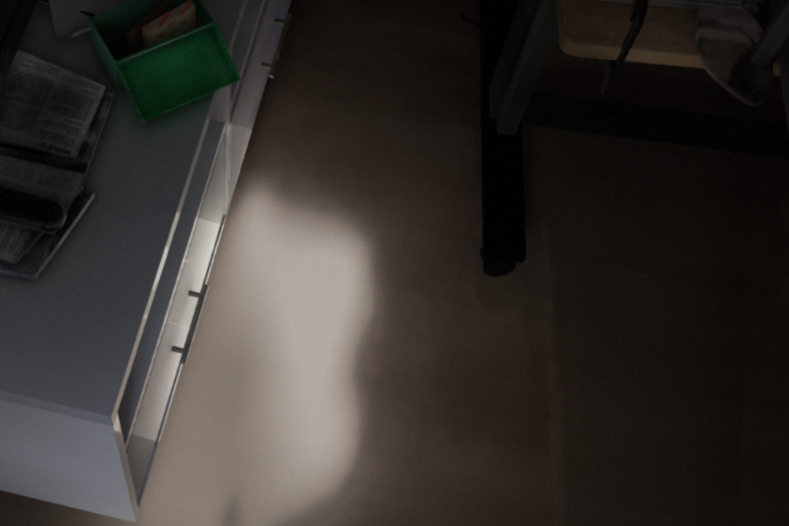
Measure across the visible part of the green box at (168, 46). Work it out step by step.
Real size: about 15.6 cm
Endpoints: (108, 73), (217, 26)
Size in pixels = sqrt((217 - 108)^2 + (73 - 26)^2) = 119 px
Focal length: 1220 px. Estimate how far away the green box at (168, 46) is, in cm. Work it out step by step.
Distance from the camera = focal length * real size / size in pixels = 1220 * 15.6 / 119 = 159.9 cm
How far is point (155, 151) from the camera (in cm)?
158.9
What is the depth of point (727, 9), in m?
1.620
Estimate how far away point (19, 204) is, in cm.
148.6
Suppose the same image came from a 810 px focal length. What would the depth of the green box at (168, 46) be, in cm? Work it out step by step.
Distance from the camera = focal length * real size / size in pixels = 810 * 15.6 / 119 = 106.2 cm
